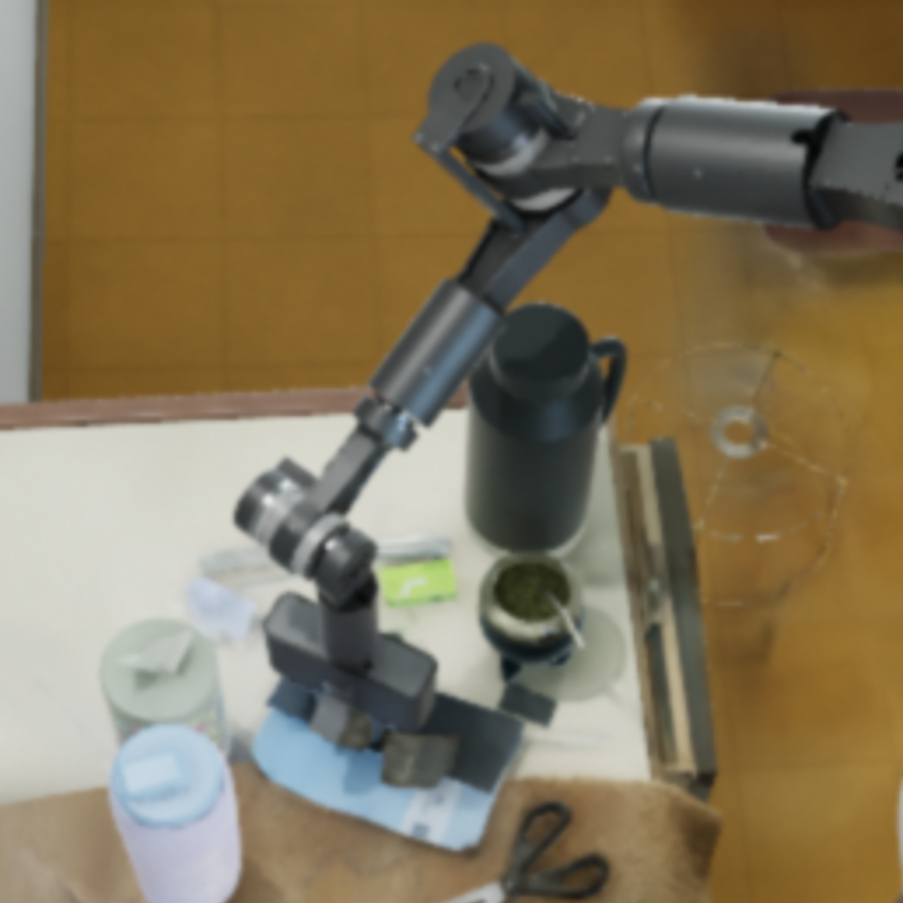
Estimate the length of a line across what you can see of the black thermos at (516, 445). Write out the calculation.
True size ≈ 11.6 cm
Endpoints: (465, 443), (597, 450)
Apparent size = √((597 − 465)² + (450 − 443)²) = 132 px
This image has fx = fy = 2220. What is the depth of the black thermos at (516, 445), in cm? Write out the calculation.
Depth = focal length × true size ÷ apparent size = 2220 × 11.6 ÷ 132 = 195.1 cm
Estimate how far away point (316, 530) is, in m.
1.693
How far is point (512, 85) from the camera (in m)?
1.582
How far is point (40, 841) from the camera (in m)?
1.916
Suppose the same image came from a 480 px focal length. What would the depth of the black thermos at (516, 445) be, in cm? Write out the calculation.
Depth = focal length × true size ÷ apparent size = 480 × 11.6 ÷ 132 = 42.2 cm
